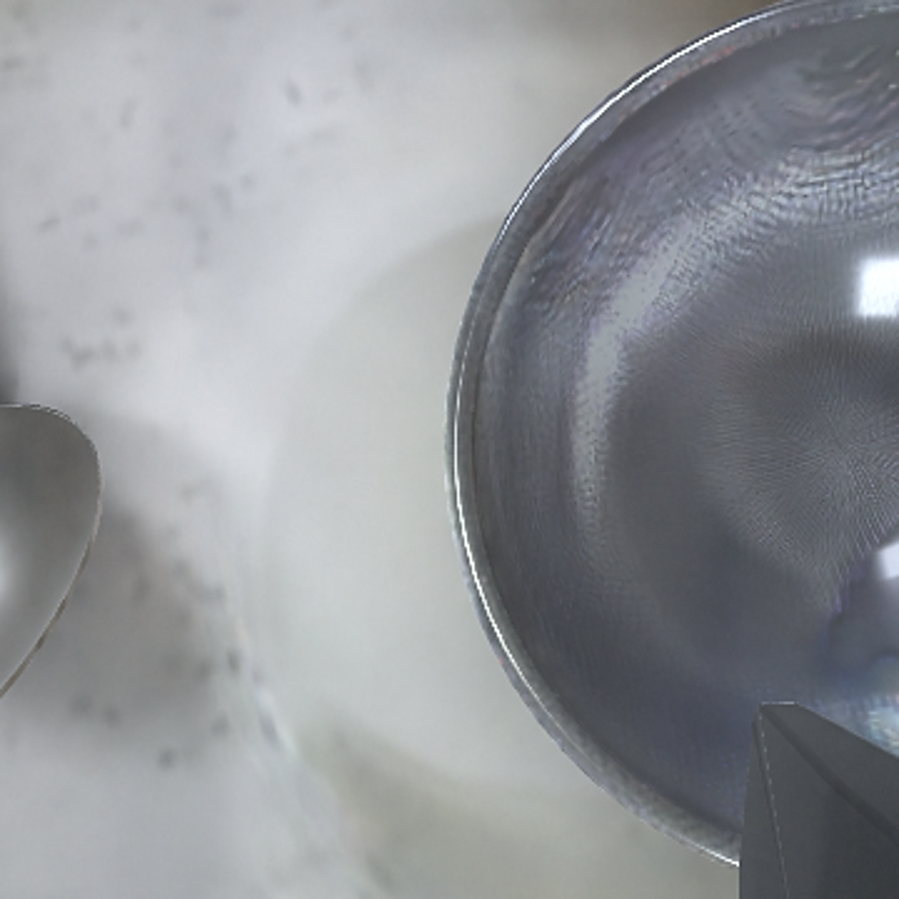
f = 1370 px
Input: Between the spot at pixel (857,630) and the spot at pixel (563,737), which lies closer to the gripper fingers? Return JSON.
Output: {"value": "spot at pixel (563,737)"}
